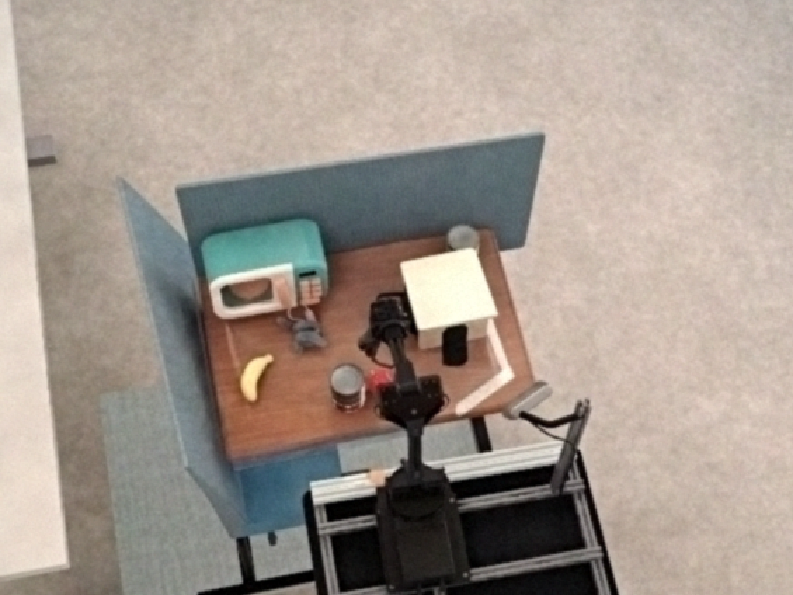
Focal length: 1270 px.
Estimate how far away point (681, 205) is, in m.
3.385
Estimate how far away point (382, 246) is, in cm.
251.5
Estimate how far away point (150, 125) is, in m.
3.413
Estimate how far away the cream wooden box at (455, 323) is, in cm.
240.1
